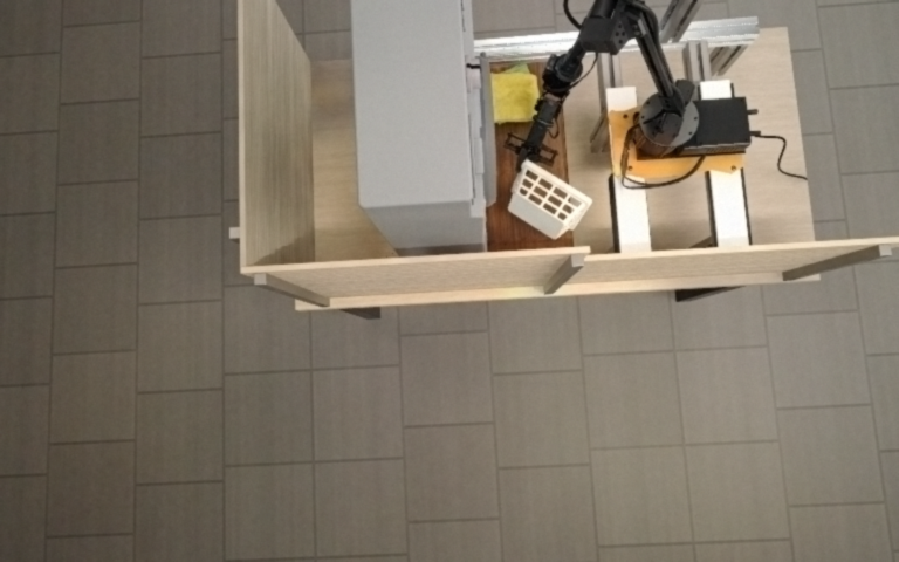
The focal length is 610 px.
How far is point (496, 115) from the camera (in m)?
1.233
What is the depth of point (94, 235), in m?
2.176
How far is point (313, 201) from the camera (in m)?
1.382
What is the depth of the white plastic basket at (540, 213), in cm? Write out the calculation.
Physical size ≈ 14.5 cm
Edge pixels: (514, 182), (578, 222)
Size in pixels = √((578 - 514)² + (222 - 182)²) = 75 px
Depth = focal length · physical size / size in pixels = 610 · 14.5 / 75 = 117.9 cm
